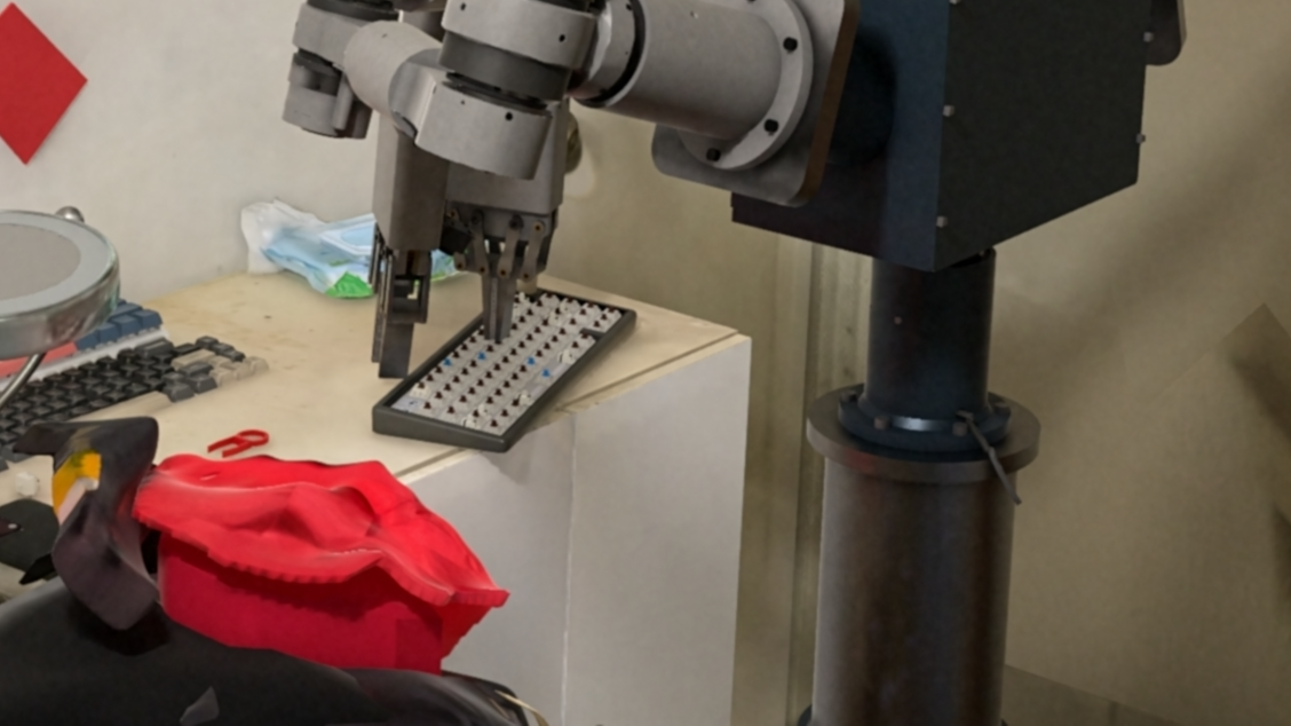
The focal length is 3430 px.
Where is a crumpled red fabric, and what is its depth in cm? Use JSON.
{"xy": [293, 558], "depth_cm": 209.2}
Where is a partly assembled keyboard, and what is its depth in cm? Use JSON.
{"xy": [549, 349], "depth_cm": 284.4}
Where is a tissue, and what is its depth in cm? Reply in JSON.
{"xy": [269, 230], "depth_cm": 306.5}
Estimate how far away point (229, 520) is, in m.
2.11
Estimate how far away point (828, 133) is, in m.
2.12
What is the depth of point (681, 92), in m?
2.08
